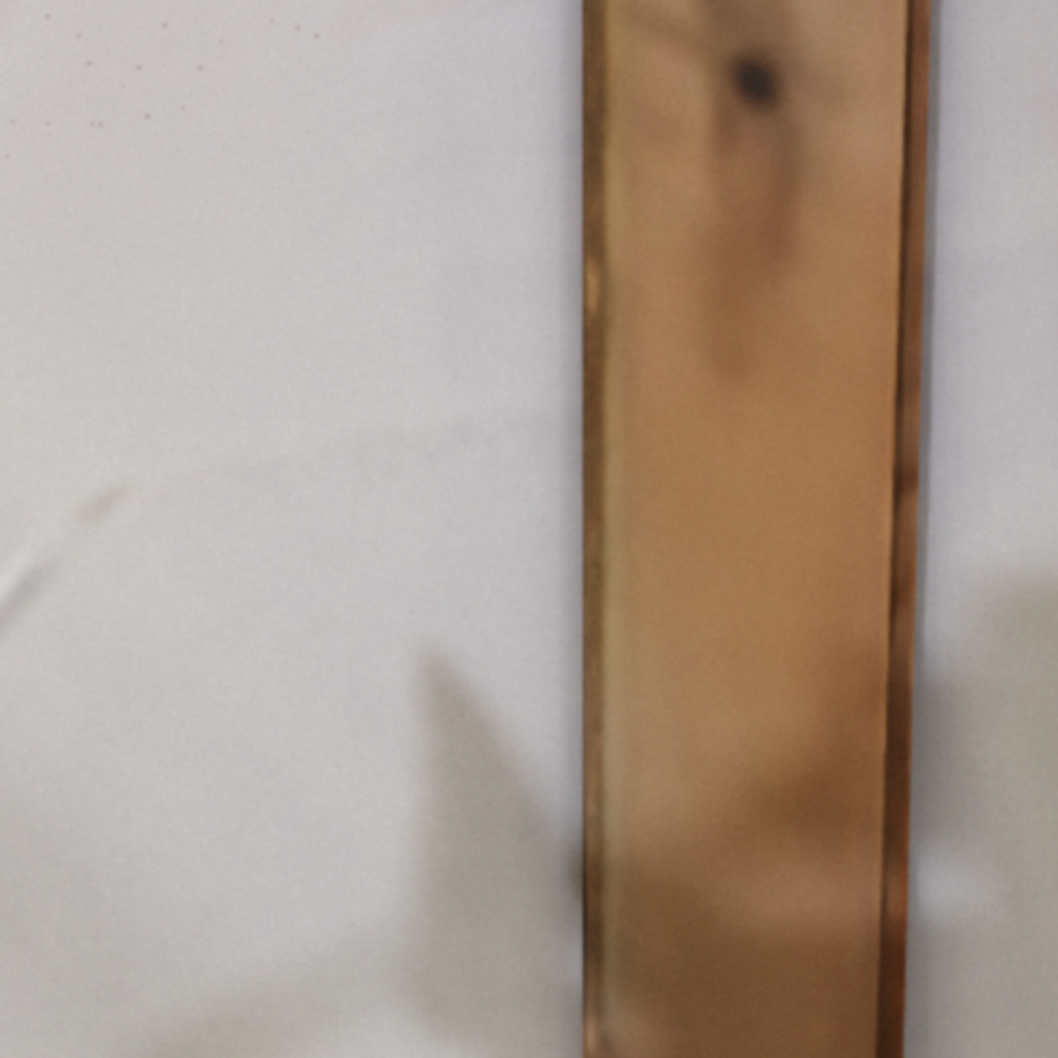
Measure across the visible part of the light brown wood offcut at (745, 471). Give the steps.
Actual size ~ 3.4 cm
Opposite edges: (583, 471), (892, 471)
Size in the image = 892 - 583 = 309 px
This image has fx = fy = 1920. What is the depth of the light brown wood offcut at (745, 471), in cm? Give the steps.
Distance = focal length * actual size / size in the image = 1920 * 3.4 / 309 = 21.1 cm
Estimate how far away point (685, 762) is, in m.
0.222
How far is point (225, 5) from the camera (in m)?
0.245
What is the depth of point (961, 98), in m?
0.228
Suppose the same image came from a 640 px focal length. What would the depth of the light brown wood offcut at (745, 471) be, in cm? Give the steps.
Distance = focal length * actual size / size in the image = 640 * 3.4 / 309 = 7.0 cm
